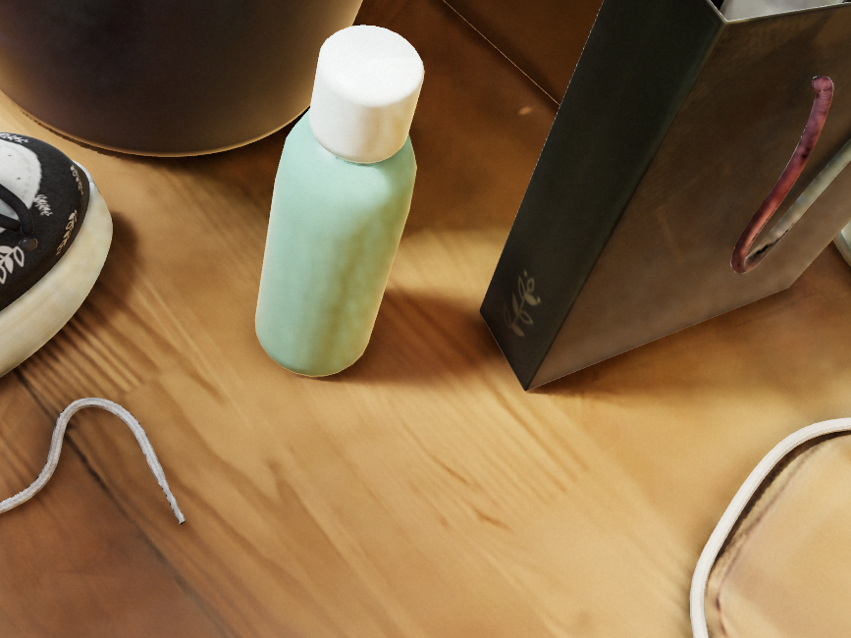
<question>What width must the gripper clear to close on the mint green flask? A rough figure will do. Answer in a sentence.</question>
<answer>For the mint green flask, the width is 5 centimeters.</answer>
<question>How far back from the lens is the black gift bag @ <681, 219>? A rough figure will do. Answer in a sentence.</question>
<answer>The black gift bag @ <681, 219> has a depth from the camera of 41 centimeters.</answer>
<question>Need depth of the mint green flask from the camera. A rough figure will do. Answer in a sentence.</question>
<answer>The range from the camera to the mint green flask is 36 centimeters.</answer>
